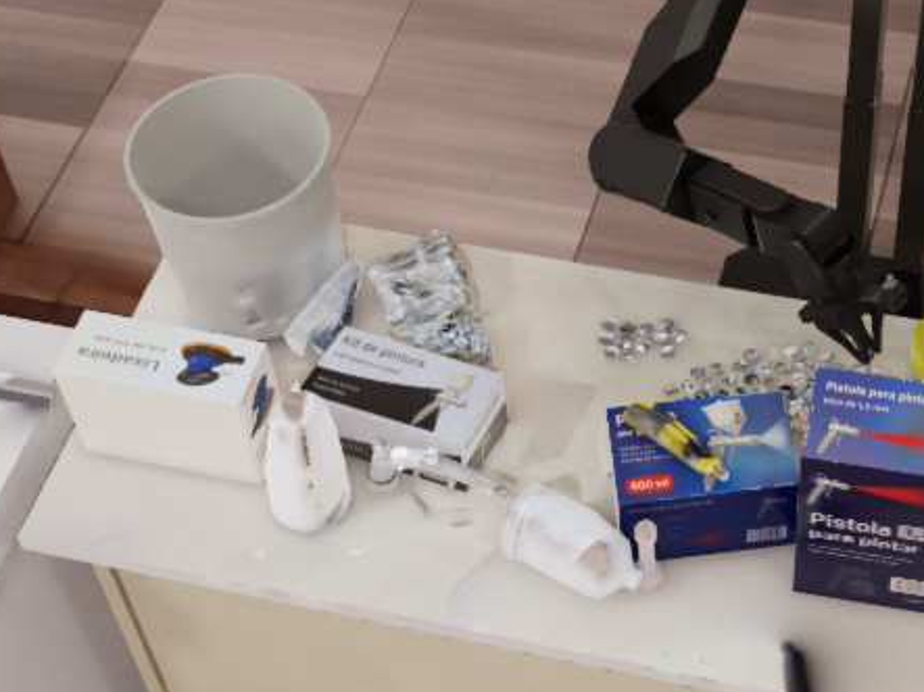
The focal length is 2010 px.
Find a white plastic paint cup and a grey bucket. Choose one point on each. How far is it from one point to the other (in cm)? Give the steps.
White plastic paint cup: at (566, 555), depth ≈ 234.2 cm
Grey bucket: at (195, 161), depth ≈ 269.8 cm
Offset in the image plane ≈ 70.7 cm
Depth offset = 269.8 - 234.2 = 35.6 cm
Distance = √(offset in the image plane² + depth offset²) = √(70.7² + 35.6²) = 79.2 cm
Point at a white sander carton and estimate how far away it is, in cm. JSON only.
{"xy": [186, 405], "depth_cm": 242.1}
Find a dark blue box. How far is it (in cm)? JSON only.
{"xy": [904, 478], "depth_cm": 215.3}
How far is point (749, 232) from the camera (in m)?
2.468
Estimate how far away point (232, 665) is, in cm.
285.6
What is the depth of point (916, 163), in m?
2.964
